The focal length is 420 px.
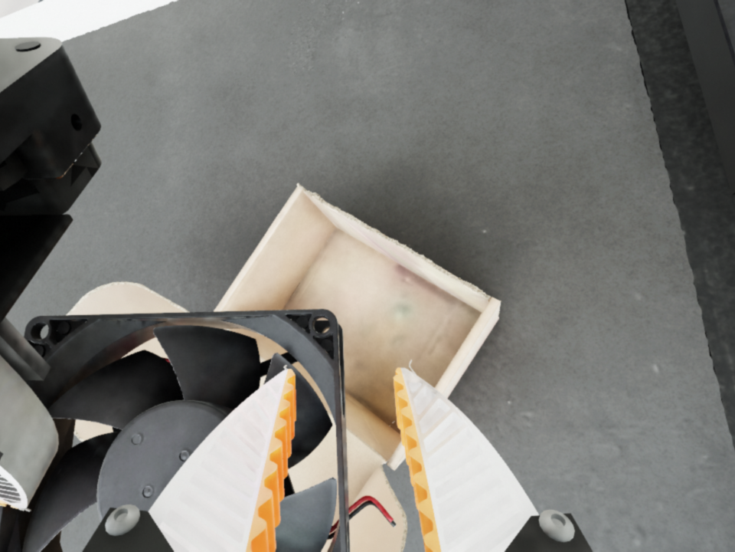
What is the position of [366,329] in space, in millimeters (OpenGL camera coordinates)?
(-2, -47, -367)

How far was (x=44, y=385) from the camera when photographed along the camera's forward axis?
113mm

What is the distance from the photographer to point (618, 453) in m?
0.302

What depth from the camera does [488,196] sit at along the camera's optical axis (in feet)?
1.211

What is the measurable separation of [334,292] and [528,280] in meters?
0.165

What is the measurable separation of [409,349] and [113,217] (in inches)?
15.35

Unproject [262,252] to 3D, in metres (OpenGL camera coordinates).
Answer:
(-0.083, 0.018, -0.322)

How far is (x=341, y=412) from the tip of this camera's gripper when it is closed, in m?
0.013

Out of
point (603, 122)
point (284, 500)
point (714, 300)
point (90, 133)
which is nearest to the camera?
point (90, 133)

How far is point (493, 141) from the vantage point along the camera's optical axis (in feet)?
1.245

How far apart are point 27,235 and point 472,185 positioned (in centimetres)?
35.5

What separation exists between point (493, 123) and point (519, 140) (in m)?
0.029

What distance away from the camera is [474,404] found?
0.333 m

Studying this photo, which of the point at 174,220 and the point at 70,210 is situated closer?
the point at 174,220

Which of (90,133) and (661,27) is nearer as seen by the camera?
(90,133)

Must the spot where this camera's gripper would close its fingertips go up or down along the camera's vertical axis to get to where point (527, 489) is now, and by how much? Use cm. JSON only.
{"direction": "down", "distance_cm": 12.6}

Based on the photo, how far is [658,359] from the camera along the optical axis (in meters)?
0.309

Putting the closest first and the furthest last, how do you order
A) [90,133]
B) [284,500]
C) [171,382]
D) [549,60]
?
[90,133], [284,500], [171,382], [549,60]

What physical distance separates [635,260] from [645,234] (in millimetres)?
22

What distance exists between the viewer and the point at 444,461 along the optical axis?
0.246 ft

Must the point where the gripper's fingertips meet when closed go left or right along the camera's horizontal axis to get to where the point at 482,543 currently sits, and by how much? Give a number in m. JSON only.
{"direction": "right", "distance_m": 0.024}

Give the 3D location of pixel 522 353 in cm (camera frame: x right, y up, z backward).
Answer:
(12.0, -6.0, -33.3)

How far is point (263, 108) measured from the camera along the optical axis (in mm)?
460

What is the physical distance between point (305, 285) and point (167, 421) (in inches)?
11.16

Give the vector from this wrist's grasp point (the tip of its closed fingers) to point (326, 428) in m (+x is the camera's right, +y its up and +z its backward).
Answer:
(-0.007, -0.018, -0.027)

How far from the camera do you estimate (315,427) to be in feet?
0.411

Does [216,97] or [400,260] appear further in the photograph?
[216,97]
